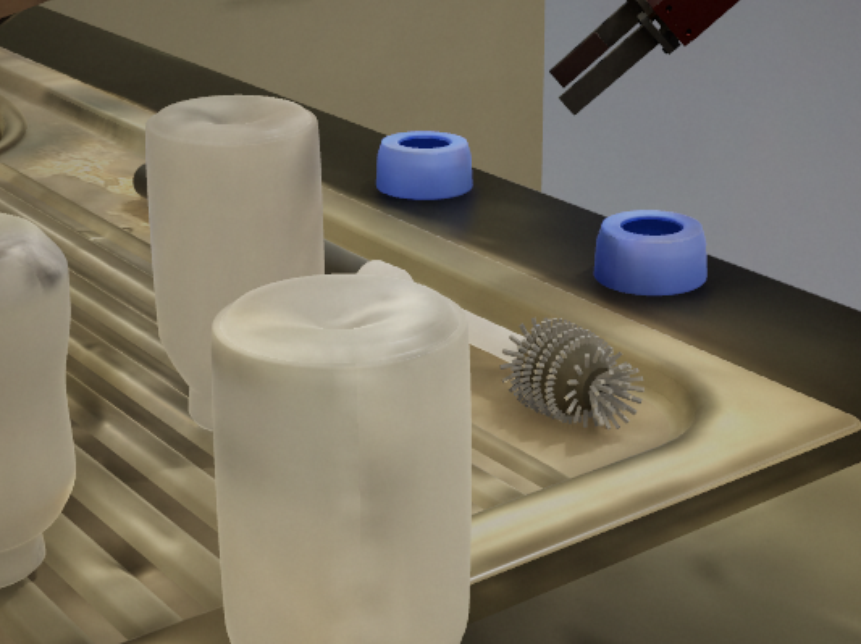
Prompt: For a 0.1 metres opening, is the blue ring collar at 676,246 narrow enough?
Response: Yes

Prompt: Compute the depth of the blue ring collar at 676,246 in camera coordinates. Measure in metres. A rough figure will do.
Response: 0.62 metres.

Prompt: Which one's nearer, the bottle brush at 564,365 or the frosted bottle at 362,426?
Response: the frosted bottle

